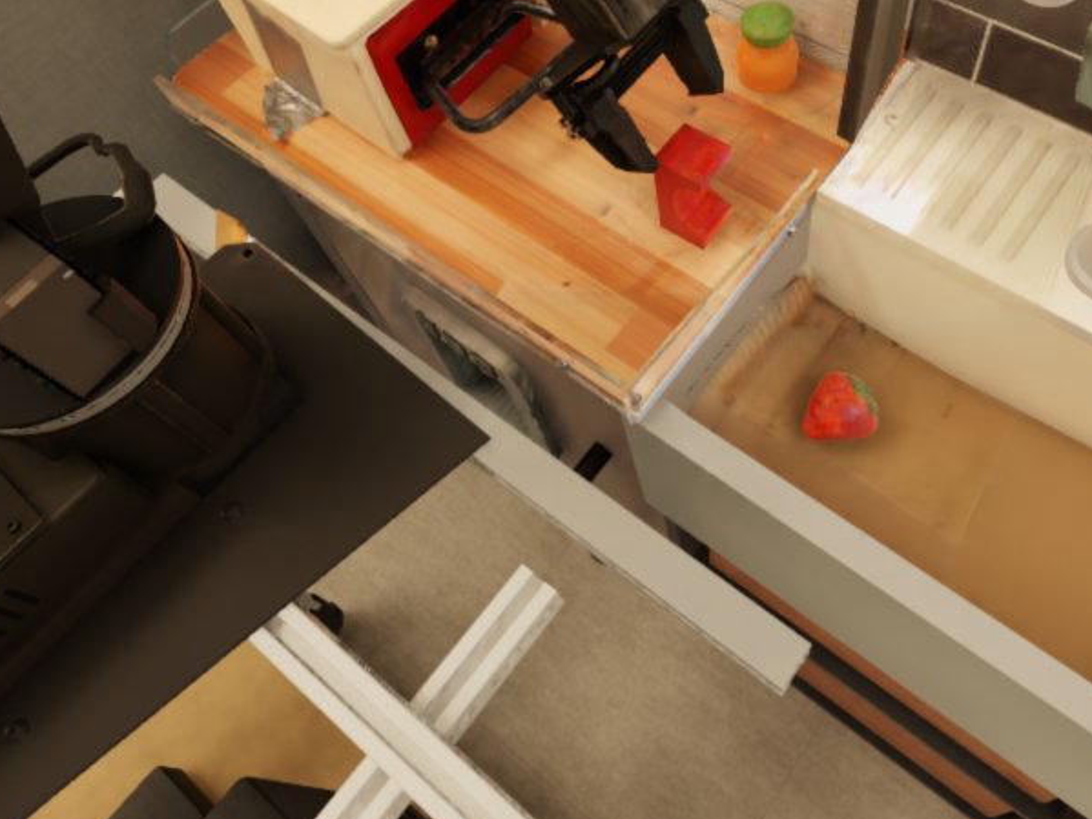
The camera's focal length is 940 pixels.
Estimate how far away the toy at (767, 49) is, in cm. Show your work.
Physical size ≈ 5.4 cm
Endpoints: (767, 0), (767, 93)
Apparent size = 93 - 0 = 93 px
Depth = focal length * physical size / apparent size = 940 * 5.4 / 93 = 54.6 cm
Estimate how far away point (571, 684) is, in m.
0.90
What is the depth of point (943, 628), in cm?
41.6
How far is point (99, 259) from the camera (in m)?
0.34
